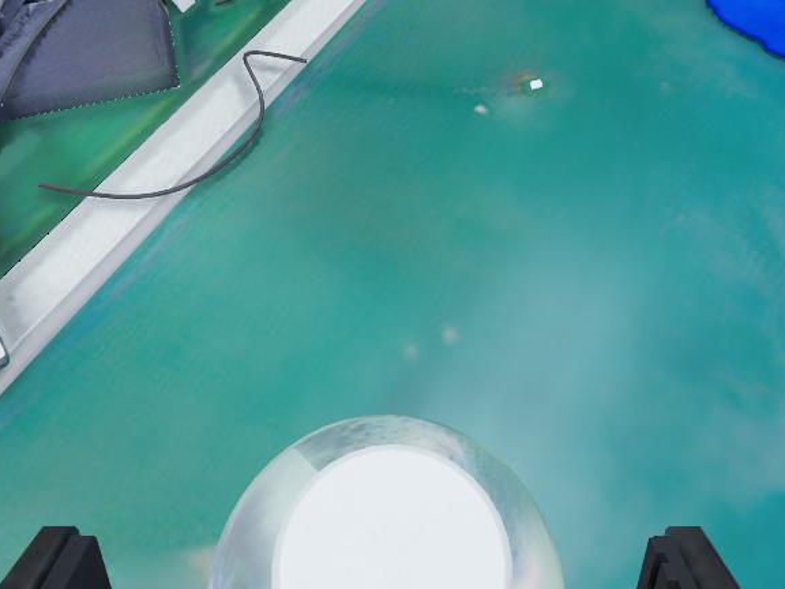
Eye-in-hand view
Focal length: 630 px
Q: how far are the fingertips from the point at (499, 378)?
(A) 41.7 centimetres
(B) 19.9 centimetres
(B) 19.9 centimetres
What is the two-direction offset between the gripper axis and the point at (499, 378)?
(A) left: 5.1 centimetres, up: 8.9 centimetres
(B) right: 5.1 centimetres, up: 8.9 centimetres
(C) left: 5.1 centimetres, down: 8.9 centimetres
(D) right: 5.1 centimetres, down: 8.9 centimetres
(D) right: 5.1 centimetres, down: 8.9 centimetres
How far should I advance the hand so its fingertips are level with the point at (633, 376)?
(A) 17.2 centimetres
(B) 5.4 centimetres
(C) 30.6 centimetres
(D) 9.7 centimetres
(A) 17.2 centimetres
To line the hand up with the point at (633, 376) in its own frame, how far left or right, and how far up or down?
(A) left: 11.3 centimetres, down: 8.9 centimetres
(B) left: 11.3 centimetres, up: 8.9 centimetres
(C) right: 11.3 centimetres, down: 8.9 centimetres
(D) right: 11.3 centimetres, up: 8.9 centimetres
(C) right: 11.3 centimetres, down: 8.9 centimetres
